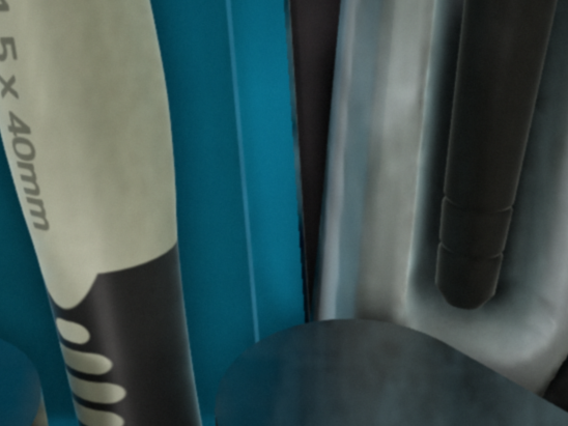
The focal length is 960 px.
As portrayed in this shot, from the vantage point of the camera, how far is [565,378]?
94 millimetres

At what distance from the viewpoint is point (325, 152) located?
0.341 feet

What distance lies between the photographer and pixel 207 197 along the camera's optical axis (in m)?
0.10

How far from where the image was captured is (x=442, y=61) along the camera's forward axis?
94 mm

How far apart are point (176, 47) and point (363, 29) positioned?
20mm

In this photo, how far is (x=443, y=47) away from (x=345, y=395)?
1.50 inches

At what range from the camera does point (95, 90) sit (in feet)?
0.23

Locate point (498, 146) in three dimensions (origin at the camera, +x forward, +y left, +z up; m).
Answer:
(0.087, -0.019, 0.006)

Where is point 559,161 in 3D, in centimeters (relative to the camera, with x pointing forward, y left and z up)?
(9.1, -2.6, 0.5)

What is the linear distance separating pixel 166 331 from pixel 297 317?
0.094ft

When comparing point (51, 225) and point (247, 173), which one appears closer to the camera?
point (51, 225)

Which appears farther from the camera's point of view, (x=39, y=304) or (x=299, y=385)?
(x=39, y=304)

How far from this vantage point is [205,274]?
106 mm

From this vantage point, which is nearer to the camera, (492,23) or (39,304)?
(492,23)

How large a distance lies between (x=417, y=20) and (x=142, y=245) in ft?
0.10

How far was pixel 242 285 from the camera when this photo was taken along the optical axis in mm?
106

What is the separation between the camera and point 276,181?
101mm

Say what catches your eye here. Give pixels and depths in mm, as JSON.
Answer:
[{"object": "white screwdriver", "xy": [39, 16], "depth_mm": 69}, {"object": "black craft knife", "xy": [501, 35], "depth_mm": 84}]
